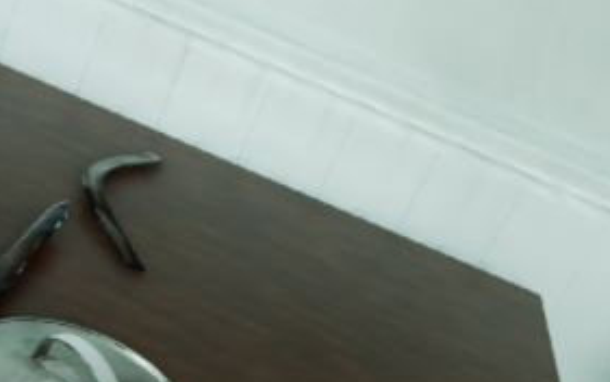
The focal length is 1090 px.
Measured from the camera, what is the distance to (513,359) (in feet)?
3.627

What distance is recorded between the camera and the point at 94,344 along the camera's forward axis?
2.652 feet

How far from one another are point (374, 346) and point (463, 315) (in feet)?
0.535

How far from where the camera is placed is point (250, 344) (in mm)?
929

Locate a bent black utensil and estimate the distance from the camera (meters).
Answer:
(103, 205), 1.001 meters

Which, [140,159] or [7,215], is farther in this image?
[140,159]

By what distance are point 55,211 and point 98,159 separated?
17.8 cm

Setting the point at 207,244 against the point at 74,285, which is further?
the point at 207,244

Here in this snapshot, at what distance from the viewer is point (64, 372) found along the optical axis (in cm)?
75.0

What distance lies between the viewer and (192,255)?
1019mm

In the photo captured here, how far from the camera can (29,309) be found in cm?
83.7

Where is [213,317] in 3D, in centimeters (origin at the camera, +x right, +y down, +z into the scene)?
(-7.9, 11.0, 94.0)

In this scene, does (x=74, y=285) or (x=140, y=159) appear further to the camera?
(x=140, y=159)

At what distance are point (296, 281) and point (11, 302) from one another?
0.315 meters

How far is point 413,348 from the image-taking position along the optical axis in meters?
1.041

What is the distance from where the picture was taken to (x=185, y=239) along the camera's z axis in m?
1.039

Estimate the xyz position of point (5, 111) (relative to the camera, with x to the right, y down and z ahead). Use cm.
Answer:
(-31.3, -8.3, 111.7)

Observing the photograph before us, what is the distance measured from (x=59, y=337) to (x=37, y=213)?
0.841 feet
